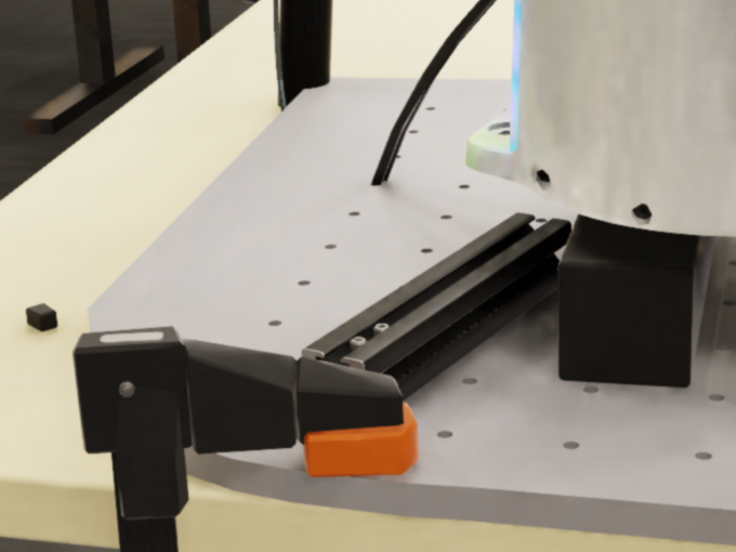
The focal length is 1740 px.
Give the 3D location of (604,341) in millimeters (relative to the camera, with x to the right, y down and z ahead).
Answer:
(81, 22, 600)

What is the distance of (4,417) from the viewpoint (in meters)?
0.630

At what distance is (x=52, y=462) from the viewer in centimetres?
59.5

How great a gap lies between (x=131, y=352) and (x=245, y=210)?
10.46 inches

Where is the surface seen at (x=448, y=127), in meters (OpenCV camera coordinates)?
(0.041, -0.077, 0.902)

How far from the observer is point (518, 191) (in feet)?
2.632

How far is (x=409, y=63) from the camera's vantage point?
1.073 meters

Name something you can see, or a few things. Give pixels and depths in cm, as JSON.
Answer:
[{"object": "slotted rail", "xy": [423, 350], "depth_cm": 61.8}]

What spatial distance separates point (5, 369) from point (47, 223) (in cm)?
17.0

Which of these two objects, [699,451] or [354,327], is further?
[354,327]

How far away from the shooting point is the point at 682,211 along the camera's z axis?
562 mm

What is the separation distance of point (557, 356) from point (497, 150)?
3.03 inches

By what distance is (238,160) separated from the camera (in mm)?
866

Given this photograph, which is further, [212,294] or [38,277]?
[38,277]

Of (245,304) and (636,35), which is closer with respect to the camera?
(636,35)

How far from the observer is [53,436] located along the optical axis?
61.3cm

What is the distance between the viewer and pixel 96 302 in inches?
27.50

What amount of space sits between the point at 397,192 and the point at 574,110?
0.230 meters
